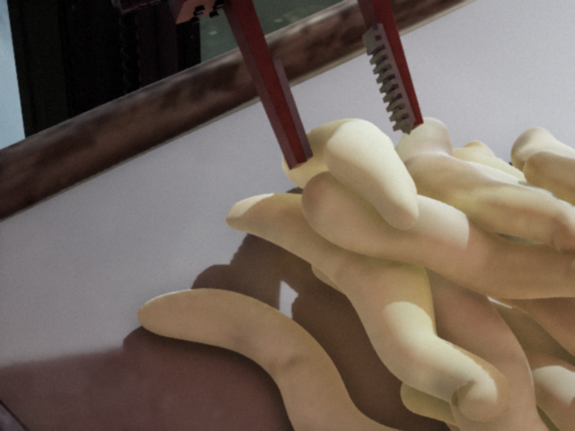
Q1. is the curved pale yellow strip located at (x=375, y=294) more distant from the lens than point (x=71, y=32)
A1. No.

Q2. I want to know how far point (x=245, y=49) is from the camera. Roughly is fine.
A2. 55 centimeters.

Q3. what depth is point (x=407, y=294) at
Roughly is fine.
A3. 49 centimeters.

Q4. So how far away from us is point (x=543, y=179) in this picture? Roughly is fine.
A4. 54 centimeters.

